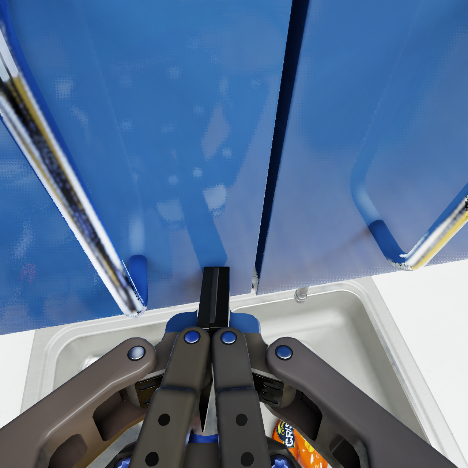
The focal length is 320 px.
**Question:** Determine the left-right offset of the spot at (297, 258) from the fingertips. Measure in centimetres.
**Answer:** right by 3.9

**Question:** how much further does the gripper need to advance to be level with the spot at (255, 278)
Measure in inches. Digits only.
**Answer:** 0.8

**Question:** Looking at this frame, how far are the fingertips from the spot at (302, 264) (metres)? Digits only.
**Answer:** 0.045

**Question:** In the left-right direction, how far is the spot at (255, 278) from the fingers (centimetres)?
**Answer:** right by 2.0

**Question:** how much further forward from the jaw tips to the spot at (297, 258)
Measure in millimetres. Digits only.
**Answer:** 10

